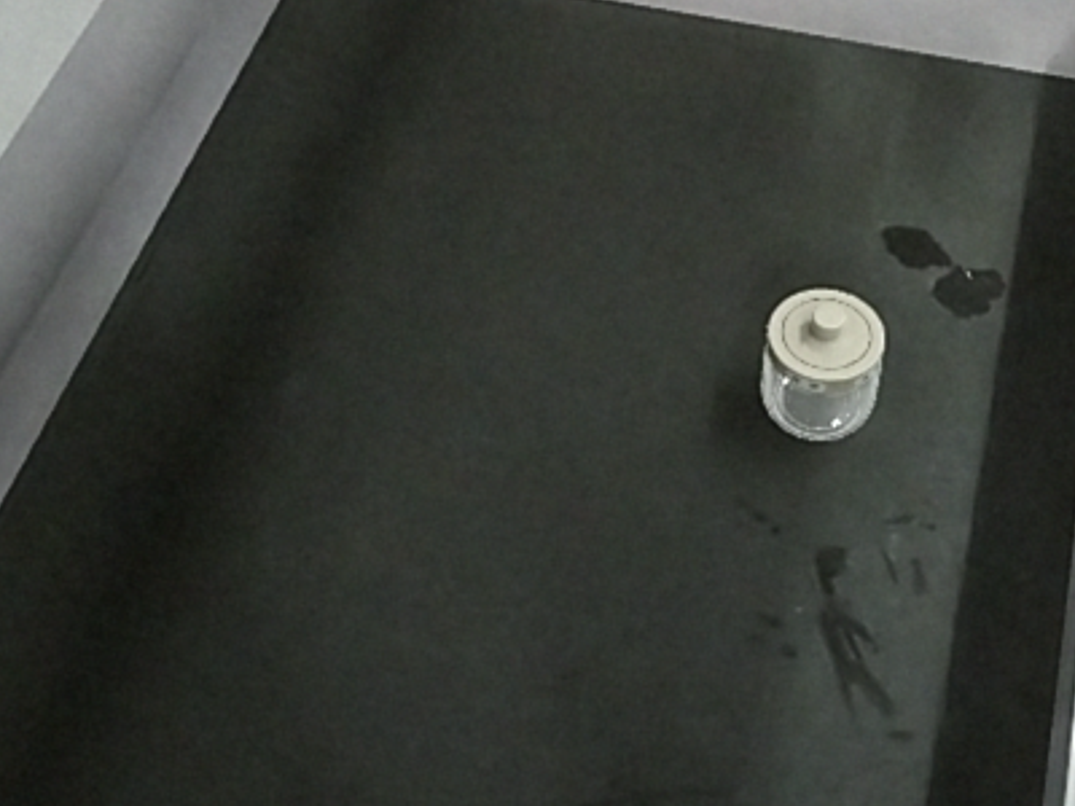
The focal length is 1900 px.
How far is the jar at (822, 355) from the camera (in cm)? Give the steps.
True size ≈ 10.5 cm
Edge pixels: (811, 440), (832, 290)
Size in the image = √((832 − 811)² + (440 − 290)²) = 151 px
Depth = focal length × true size ÷ size in the image = 1900 × 10.5 ÷ 151 = 132.1 cm
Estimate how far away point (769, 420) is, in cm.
134.7
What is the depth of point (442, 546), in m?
1.28
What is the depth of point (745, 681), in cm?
121.3
